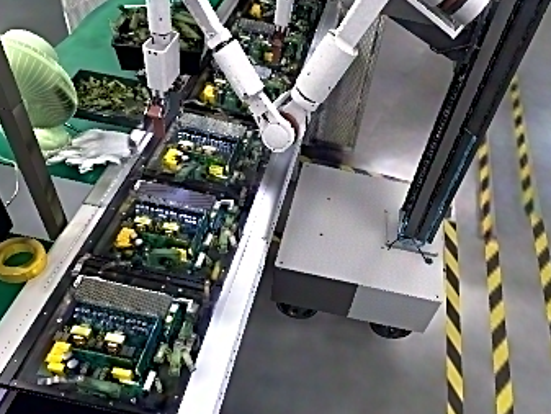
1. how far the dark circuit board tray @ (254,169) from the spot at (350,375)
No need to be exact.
Roughly 3 ft.
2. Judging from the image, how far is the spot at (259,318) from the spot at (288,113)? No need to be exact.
3 ft
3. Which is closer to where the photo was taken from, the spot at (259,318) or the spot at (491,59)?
The spot at (491,59) is nearer.
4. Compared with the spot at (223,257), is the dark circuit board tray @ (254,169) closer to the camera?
No.
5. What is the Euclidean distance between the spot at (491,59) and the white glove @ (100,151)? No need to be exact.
They're about 3 ft apart.
